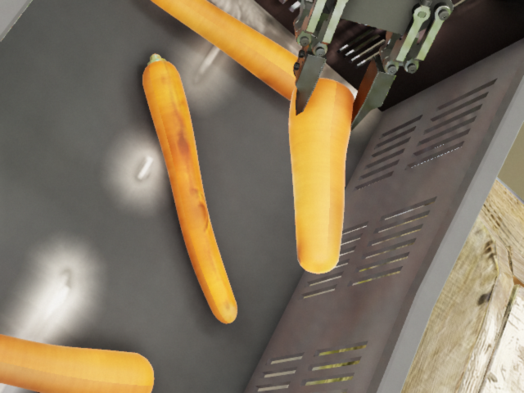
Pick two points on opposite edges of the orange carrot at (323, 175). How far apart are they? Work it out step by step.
True span ≈ 3.5 cm
Edge pixels: (292, 173), (344, 177)
Span in the image = √((344 − 292)² + (177 − 173)²) = 52 px
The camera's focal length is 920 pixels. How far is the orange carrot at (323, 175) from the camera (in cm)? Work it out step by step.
Depth = focal length × true span / span in the image = 920 × 3.5 / 52 = 61.9 cm
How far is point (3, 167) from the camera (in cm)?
73.5
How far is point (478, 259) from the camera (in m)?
0.775
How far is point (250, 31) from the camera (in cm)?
84.4
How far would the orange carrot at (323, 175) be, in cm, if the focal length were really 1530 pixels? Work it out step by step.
Depth = focal length × true span / span in the image = 1530 × 3.5 / 52 = 103.0 cm
